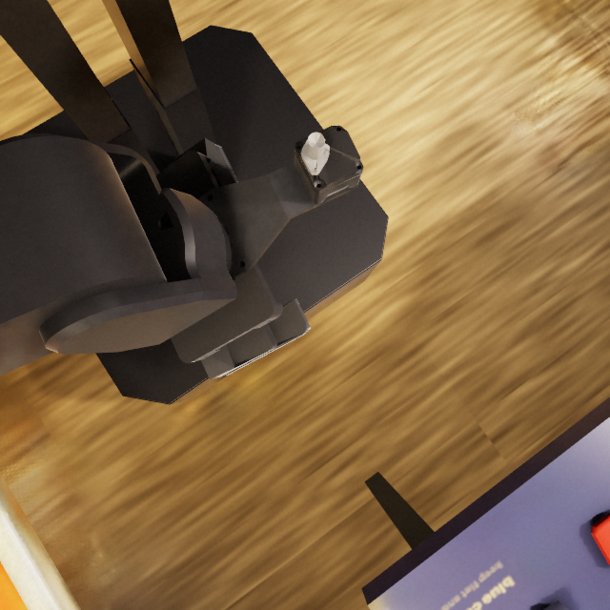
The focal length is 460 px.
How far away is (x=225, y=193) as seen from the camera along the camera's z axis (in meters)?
0.241

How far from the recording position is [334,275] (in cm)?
88.9

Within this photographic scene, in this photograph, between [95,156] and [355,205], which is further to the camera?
[355,205]

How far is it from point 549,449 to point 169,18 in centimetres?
54.9

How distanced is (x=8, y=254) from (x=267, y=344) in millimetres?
143

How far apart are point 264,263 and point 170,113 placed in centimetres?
36.7

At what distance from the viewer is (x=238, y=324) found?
9.64 inches

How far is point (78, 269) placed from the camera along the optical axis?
15.0cm

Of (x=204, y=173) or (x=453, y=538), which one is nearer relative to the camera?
(x=204, y=173)

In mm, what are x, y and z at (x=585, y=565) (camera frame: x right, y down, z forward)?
(244, 226, 402)

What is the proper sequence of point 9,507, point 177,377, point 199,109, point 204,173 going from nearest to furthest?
point 204,173 < point 9,507 < point 199,109 < point 177,377

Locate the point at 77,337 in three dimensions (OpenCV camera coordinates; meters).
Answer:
(-0.080, 0.012, 0.162)

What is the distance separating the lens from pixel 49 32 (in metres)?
0.386

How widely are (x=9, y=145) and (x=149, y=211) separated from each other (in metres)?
0.058

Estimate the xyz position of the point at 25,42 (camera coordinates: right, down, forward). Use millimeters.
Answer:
(-230, -215, 380)

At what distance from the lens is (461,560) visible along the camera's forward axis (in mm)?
399

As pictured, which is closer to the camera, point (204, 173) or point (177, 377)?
point (204, 173)

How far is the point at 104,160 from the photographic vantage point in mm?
177

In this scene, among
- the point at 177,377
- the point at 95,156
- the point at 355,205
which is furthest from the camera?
the point at 355,205

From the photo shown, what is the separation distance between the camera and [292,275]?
0.886m

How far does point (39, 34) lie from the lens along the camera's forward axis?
382mm

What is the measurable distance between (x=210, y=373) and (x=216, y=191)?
0.105 metres

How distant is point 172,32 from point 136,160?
341 mm
